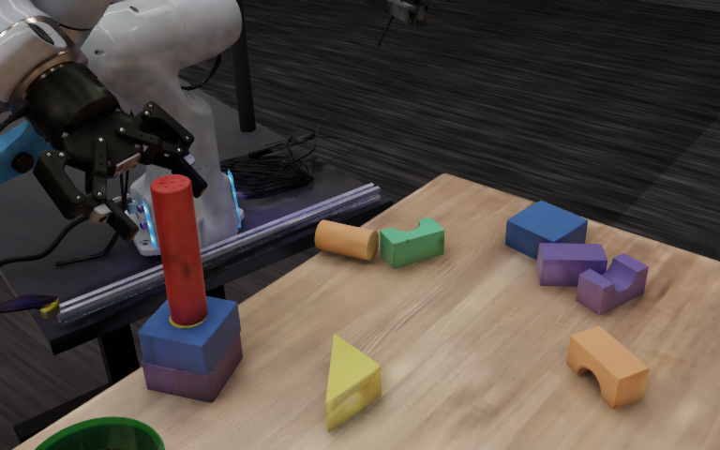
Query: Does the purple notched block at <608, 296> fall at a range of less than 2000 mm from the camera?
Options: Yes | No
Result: Yes
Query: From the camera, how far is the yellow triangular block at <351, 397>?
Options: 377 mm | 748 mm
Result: 748 mm
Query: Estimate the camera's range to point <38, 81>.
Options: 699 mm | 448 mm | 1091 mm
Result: 699 mm
